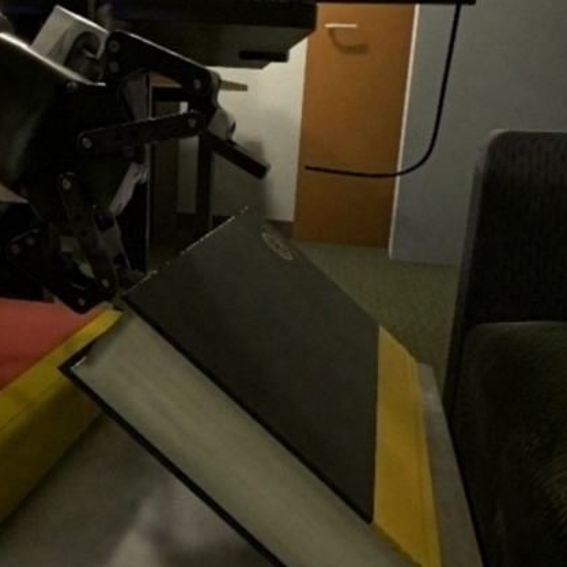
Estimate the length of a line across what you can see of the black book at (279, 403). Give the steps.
Actual size: about 15.8 cm
Endpoints: (145, 278), (439, 552)
Size in the image = sqrt((439 - 145)^2 + (552 - 278)^2) = 402 px
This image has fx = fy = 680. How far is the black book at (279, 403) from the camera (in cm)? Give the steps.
Distance = focal length * actual size / size in the image = 680 * 15.8 / 402 = 26.7 cm
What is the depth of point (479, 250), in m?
0.851
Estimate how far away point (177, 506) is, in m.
0.347
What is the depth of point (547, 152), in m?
0.799
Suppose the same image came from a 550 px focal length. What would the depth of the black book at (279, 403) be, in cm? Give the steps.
Distance = focal length * actual size / size in the image = 550 * 15.8 / 402 = 21.6 cm
